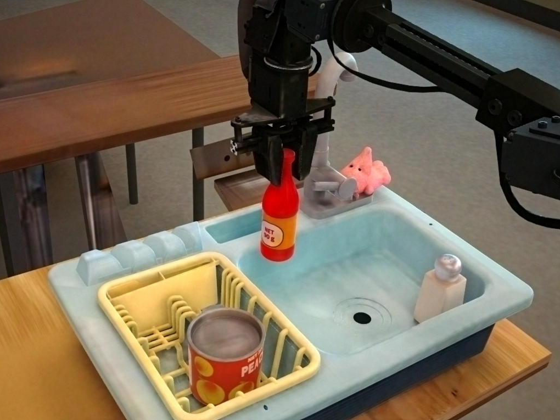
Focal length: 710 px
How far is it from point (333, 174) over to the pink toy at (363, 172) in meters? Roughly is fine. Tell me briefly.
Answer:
approx 0.05 meters
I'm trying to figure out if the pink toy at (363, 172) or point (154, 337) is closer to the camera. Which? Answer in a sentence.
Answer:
It looks like point (154, 337) is nearer.
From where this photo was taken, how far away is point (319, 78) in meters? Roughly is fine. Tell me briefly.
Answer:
Somewhere near 0.72 meters.
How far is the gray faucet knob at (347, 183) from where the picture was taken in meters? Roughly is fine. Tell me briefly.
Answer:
Depth: 0.73 meters.
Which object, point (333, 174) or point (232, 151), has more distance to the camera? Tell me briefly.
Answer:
Point (333, 174).
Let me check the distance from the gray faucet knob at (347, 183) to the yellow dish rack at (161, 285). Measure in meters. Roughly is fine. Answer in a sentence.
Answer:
I'd say 0.22 meters.
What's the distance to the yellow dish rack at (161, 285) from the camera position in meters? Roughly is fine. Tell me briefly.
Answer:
Approximately 0.65 meters.
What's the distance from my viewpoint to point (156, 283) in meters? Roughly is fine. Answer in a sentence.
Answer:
That's 0.65 meters.
